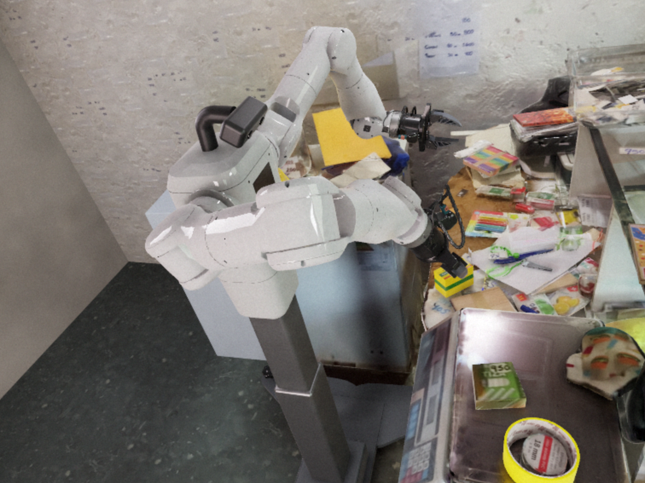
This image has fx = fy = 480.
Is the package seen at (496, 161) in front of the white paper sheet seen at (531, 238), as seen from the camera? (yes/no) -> no
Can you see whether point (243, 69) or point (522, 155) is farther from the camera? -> point (243, 69)
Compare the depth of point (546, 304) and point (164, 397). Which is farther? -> point (164, 397)
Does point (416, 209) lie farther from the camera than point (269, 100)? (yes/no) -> no
